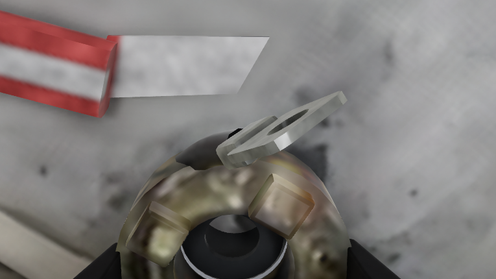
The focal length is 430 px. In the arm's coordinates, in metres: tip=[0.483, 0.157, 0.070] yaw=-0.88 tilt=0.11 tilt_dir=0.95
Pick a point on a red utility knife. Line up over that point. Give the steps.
Red utility knife: at (32, 47)
Spot straight below the gripper: (236, 212)
Error right in the image ≈ -0.048 m
Error up in the image ≈ 0.052 m
Image right, in the arm's axes = (cos(yaw), sin(yaw)) = (cos(-0.88), sin(-0.88)) = (0.637, -0.771)
Image up, in the arm's axes = (-sin(yaw), cos(yaw)) = (0.771, 0.637)
Move = error right × image right + error up × image up = -0.048 × (0.637, -0.771) + 0.052 × (0.771, 0.637) = (0.010, 0.070) m
New position = tip + move = (0.483, 0.157) + (0.010, 0.070) = (0.493, 0.227) m
Distance to move = √(0.010² + 0.070²) = 0.071 m
Already lined up (within 0.02 m)? 0.071 ≥ 0.02, so no
